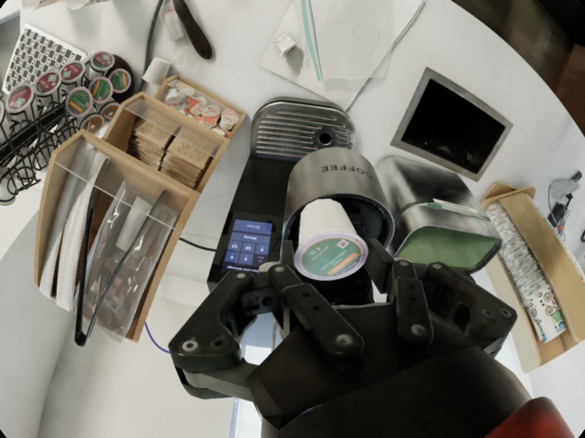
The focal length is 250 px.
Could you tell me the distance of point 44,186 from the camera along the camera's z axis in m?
0.165

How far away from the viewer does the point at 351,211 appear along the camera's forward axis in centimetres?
23.7

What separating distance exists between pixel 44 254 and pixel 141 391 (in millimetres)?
631

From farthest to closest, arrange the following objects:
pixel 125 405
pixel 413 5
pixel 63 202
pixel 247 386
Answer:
pixel 125 405, pixel 413 5, pixel 63 202, pixel 247 386

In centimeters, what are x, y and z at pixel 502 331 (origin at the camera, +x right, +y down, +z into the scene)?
(8.6, 4.6, 6.8)

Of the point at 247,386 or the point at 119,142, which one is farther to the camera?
the point at 119,142

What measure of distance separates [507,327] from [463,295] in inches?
1.12

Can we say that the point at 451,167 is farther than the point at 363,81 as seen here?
Yes

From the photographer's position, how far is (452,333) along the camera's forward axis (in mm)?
72

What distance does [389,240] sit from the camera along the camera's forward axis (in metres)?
0.258

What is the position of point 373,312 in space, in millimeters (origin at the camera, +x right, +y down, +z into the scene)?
(32, 37, 90)

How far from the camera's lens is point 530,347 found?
0.985 feet

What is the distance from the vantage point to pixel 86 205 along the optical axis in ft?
0.687

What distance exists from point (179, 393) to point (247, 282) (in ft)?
2.560

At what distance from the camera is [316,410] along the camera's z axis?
38 mm

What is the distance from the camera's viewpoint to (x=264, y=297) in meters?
0.114

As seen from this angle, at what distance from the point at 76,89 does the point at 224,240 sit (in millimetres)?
344

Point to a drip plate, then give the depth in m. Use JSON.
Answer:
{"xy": [311, 130], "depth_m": 0.431}
